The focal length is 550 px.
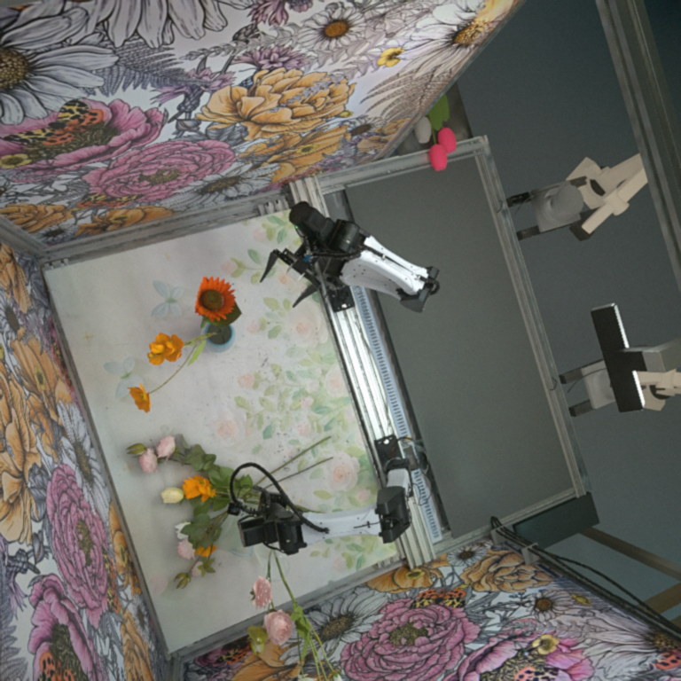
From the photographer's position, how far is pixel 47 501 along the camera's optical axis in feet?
3.492

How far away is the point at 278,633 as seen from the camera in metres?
1.201

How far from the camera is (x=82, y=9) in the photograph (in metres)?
0.658

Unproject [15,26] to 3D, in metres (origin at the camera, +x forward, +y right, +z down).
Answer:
(0.649, -0.386, -0.373)

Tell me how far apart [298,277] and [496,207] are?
0.897 m

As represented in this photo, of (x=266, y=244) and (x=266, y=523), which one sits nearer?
(x=266, y=523)

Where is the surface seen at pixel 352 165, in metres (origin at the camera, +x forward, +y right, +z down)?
(1.690, 0.037, -0.542)

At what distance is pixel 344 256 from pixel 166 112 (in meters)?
0.427

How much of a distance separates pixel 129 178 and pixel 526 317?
1269 millimetres

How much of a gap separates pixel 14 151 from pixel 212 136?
368mm

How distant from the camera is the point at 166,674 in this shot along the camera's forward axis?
1471 millimetres

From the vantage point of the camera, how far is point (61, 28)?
2.218 ft

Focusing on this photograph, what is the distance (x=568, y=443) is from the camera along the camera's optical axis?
182.8 cm

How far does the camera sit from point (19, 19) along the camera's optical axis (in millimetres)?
641

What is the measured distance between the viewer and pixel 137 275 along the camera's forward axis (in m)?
1.524

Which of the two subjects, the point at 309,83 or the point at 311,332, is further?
the point at 311,332

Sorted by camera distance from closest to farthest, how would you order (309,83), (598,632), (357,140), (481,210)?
1. (309,83)
2. (598,632)
3. (357,140)
4. (481,210)
